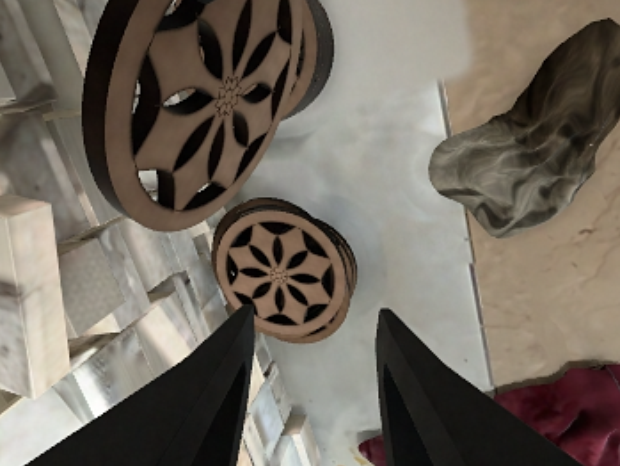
Of the grey cloth at (585,95) and pixel (311,353), the one farther from the camera is pixel (311,353).
The range from the camera to the brown carved disc at (151,50) is fourteen centimetres.
Relative to the camera, pixel (139,345) sits at a depth of thirty-eight centimetres.
Along the camera's viewing axis, pixel (608,425) is forty-two centimetres out.
In this photo, of pixel (414,360) and pixel (263,376), the one closer to the camera is pixel (414,360).
